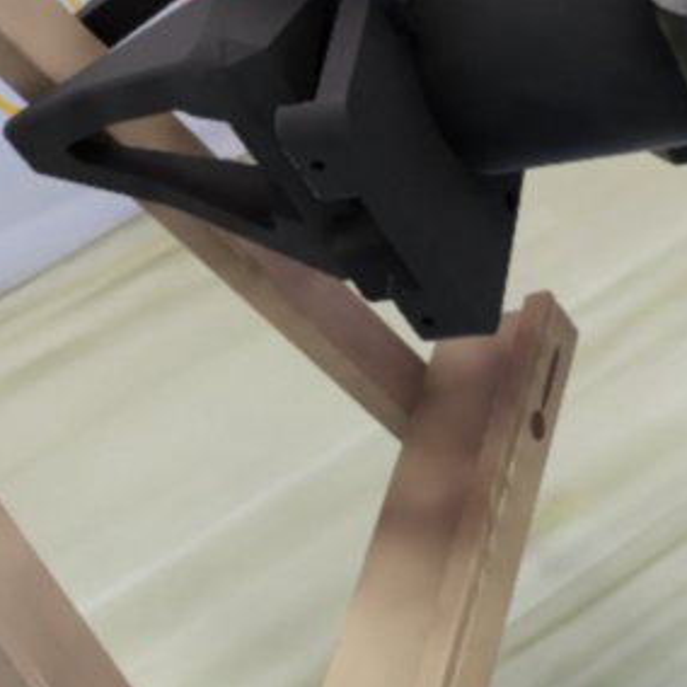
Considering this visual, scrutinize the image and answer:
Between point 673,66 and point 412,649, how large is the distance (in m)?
0.146

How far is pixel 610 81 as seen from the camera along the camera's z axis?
0.298m

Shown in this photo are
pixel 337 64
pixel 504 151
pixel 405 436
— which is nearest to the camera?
pixel 337 64

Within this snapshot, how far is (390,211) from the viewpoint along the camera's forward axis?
0.986 feet

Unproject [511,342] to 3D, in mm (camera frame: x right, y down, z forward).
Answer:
(40, -1, 436)

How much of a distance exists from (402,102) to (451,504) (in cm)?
12.9

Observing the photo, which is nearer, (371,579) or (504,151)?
(504,151)

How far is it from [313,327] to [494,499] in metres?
0.057

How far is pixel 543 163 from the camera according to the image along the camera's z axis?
324mm

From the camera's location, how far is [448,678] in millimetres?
368

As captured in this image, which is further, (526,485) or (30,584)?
(526,485)

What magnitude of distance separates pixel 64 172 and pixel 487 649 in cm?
13.2

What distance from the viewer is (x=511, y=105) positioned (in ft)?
1.009

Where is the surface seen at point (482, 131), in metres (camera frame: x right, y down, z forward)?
(0.024, -0.037, 0.314)

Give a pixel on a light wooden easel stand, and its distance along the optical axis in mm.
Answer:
[426, 574], 395 mm

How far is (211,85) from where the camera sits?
1.017 feet

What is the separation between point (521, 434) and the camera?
411 millimetres

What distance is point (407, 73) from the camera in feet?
1.007
